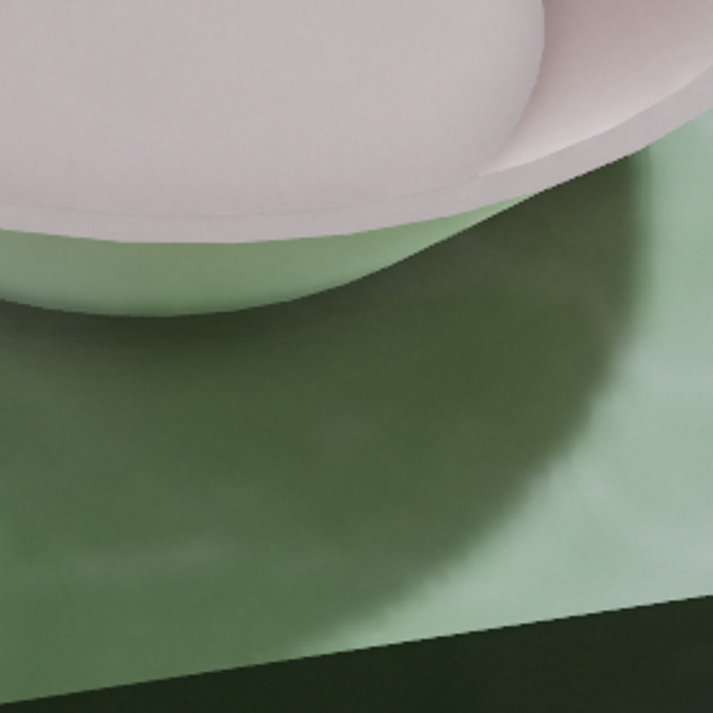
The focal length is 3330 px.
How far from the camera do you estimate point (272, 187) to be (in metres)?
0.29

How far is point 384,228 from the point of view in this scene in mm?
249

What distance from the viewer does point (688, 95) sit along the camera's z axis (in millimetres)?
258

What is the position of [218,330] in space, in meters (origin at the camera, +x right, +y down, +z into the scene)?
(-0.012, -0.002, 0.281)

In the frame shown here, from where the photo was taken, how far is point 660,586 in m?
0.27

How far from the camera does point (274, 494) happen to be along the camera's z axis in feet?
0.88

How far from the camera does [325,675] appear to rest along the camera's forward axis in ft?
0.85

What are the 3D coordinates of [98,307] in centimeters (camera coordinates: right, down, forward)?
(-2.1, -0.4, 27.7)

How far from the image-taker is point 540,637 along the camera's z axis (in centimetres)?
26.4

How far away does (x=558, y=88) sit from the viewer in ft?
0.97

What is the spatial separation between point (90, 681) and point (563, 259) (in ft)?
0.21

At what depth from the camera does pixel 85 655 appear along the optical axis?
0.838 feet

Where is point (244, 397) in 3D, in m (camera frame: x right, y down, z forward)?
(-0.009, 0.003, 0.276)

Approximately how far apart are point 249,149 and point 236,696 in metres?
0.06

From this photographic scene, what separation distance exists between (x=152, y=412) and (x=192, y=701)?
2.7 cm
